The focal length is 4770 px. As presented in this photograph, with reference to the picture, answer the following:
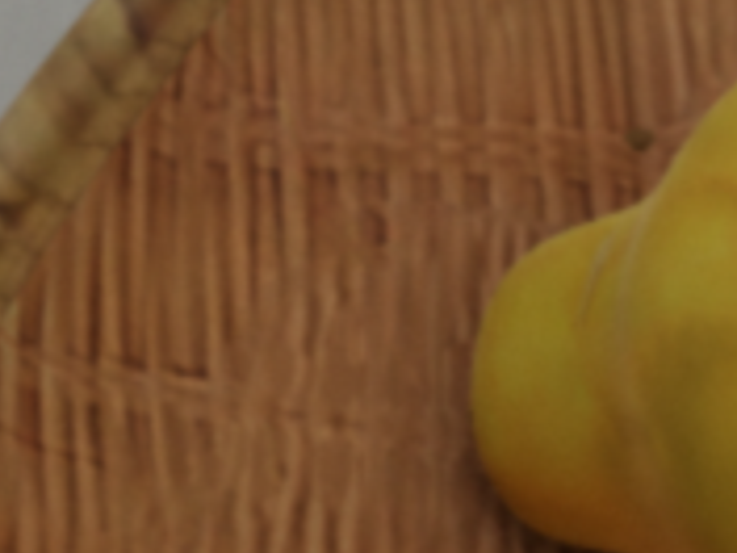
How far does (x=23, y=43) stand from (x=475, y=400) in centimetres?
19.2

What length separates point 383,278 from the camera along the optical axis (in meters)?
0.589

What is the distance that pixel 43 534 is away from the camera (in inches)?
21.52

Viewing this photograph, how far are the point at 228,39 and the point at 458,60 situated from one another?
3.0 cm

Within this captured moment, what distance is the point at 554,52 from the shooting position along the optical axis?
0.608 meters

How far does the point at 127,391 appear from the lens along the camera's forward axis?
0.570 meters

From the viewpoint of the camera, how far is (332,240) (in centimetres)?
59.0

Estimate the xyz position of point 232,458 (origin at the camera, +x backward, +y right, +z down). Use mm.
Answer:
(-567, -16, 22)

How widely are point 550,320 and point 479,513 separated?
0.117 feet

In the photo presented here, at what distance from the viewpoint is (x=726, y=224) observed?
50.9 cm

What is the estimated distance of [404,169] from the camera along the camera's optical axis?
1.957 ft

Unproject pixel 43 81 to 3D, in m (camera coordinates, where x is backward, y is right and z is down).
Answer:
(-0.587, -0.040, -0.024)

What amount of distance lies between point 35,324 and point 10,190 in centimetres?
1.8

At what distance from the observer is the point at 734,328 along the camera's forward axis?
19.85 inches

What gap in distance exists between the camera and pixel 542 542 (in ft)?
1.887

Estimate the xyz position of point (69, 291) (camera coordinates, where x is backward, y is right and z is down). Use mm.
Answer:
(-575, -36, 2)
